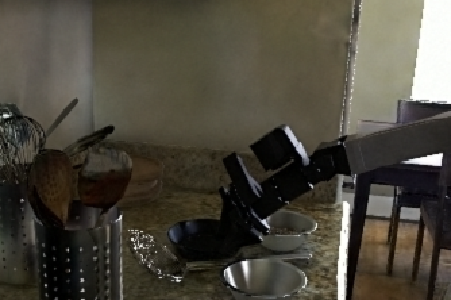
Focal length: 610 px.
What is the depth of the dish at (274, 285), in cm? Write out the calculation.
True size ≈ 12.6 cm
Edges: (225, 285), (305, 285)
Apparent size = 305 - 225 = 80 px
Depth = focal length · true size / apparent size = 610 · 12.6 / 80 = 96.1 cm
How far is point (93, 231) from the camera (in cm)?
80.7
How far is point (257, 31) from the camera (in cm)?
141.6
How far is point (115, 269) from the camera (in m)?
0.855
